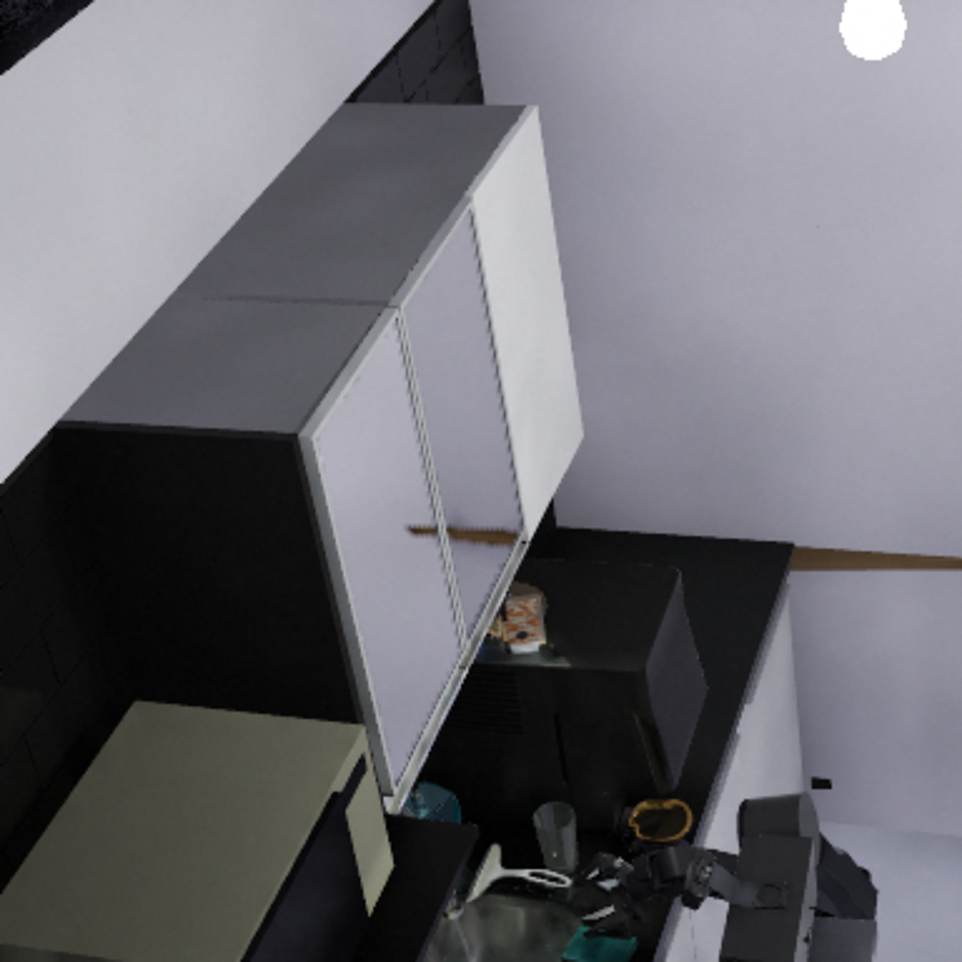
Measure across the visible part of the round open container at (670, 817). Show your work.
Real span ≈ 11.6 cm
Edge pixels: (629, 827), (690, 827)
Apparent span = 690 - 629 = 61 px
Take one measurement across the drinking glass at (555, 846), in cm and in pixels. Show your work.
Real span ≈ 13.3 cm
Edge pixels: (553, 802), (557, 873)
Apparent span = √((557 - 553)² + (873 - 802)²) = 71 px
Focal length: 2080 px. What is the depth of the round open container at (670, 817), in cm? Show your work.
Distance from the camera = focal length × real span / apparent span = 2080 × 11.6 / 61 = 395.5 cm
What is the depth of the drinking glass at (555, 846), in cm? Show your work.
Distance from the camera = focal length × real span / apparent span = 2080 × 13.3 / 71 = 389.6 cm
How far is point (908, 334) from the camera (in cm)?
430.5
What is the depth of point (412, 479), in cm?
303.0
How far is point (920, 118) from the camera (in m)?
4.029
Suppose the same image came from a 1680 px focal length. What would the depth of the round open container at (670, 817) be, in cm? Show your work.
Distance from the camera = focal length × real span / apparent span = 1680 × 11.6 / 61 = 319.5 cm
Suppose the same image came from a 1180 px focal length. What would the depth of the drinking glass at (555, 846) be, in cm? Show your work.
Distance from the camera = focal length × real span / apparent span = 1180 × 13.3 / 71 = 221.0 cm
